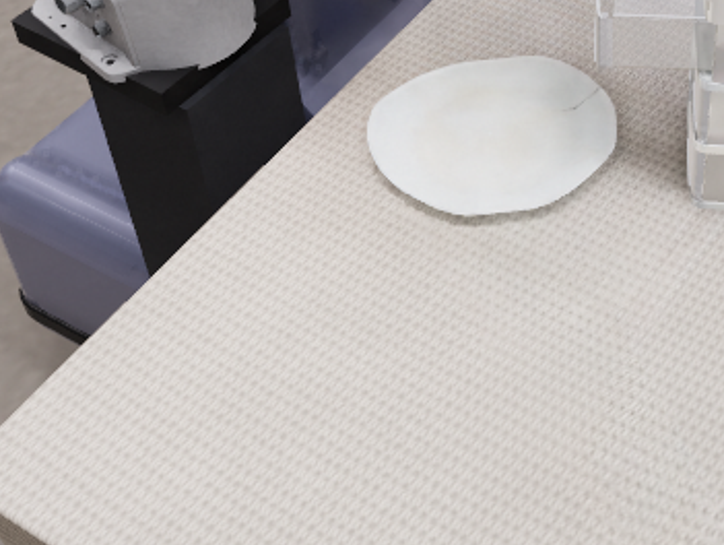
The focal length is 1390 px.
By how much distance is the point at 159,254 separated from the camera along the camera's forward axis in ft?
4.856

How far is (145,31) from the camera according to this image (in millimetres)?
1216

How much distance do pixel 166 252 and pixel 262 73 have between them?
25.7cm

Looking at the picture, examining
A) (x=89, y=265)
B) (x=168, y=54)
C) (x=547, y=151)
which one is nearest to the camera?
(x=547, y=151)

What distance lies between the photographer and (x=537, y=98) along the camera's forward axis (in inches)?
47.12

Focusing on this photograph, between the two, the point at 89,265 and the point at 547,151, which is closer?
the point at 547,151

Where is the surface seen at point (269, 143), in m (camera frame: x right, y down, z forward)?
(-0.091, -0.126, 1.362)

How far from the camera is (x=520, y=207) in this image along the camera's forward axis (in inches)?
43.06

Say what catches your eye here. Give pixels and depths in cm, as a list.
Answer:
- white oval disc [425,139]: 117.7 cm

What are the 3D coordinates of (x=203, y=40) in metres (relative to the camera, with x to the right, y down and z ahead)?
(-0.142, -0.207, 1.233)

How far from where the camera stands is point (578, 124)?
1166 millimetres

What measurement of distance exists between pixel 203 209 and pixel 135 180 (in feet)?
0.325

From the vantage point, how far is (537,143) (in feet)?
3.801

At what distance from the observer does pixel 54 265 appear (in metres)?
1.732

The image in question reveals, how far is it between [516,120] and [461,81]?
0.068 meters

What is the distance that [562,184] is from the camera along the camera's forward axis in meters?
1.109

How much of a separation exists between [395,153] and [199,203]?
262 millimetres
